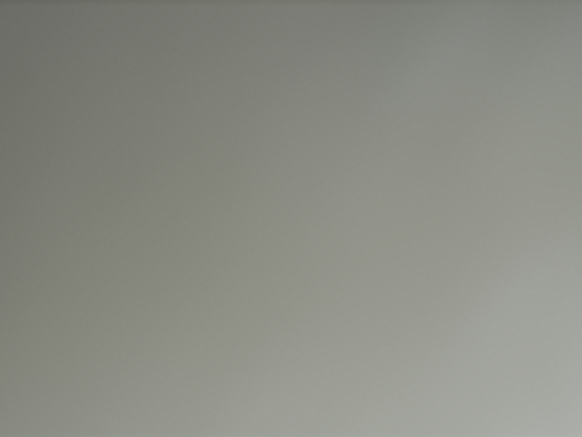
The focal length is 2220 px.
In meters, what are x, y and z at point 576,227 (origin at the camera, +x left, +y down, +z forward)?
(-0.457, 0.014, 3.560)

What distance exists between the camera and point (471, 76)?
3.164 meters

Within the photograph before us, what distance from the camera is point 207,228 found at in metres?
3.223

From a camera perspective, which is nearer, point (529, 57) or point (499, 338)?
point (529, 57)

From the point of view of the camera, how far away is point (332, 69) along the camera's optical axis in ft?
9.992

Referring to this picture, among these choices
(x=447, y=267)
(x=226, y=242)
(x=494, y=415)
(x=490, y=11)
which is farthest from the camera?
(x=494, y=415)

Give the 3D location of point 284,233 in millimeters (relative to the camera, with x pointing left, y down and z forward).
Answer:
(10, 22, 3298)

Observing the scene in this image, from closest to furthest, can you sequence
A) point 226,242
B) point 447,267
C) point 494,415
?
1. point 226,242
2. point 447,267
3. point 494,415

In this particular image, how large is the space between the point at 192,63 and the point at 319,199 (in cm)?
41.0

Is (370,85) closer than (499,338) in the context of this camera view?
Yes

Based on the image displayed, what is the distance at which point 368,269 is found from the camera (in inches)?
135.76

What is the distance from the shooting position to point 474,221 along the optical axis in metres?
3.448

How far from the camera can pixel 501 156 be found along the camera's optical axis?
3.340 metres

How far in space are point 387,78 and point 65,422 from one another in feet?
2.640

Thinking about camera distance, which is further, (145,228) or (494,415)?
(494,415)

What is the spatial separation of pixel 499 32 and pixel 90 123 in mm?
594

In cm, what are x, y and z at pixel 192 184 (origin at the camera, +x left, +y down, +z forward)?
(13.8, -4.9, 313.2)

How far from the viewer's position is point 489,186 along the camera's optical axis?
3.390m

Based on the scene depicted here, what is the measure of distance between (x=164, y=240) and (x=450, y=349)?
70.0cm

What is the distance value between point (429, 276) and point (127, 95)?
771 mm

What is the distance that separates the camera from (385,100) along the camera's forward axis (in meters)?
3.137

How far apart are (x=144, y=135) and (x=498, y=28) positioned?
51.8 centimetres

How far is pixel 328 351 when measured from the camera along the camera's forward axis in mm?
3590
